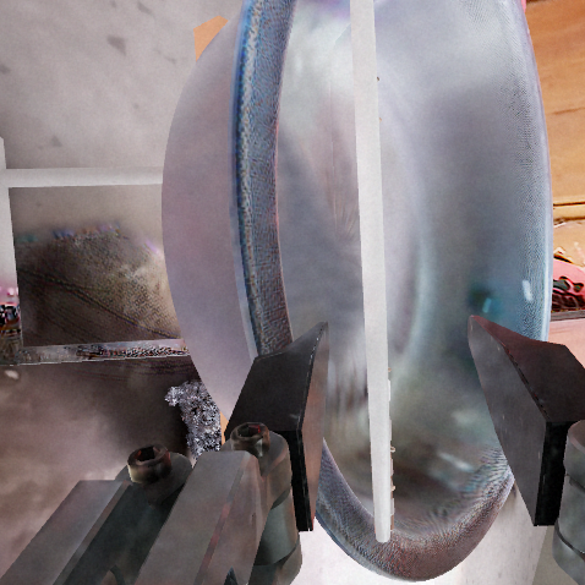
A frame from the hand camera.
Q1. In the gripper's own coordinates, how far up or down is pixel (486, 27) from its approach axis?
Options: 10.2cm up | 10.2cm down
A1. 10.2cm up

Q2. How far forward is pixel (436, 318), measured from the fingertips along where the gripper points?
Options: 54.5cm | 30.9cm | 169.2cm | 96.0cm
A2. 30.9cm

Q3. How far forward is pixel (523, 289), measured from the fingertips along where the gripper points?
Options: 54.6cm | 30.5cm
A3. 30.5cm

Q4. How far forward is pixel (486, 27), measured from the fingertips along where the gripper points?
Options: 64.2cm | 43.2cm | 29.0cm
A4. 29.0cm

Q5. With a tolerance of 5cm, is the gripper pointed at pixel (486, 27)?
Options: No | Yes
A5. No

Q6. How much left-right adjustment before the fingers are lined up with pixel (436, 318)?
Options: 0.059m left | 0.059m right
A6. 0.059m right

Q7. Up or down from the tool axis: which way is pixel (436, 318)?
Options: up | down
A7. down

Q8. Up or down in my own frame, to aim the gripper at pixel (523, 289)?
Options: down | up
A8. down

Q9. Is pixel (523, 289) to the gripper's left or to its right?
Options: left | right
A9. right

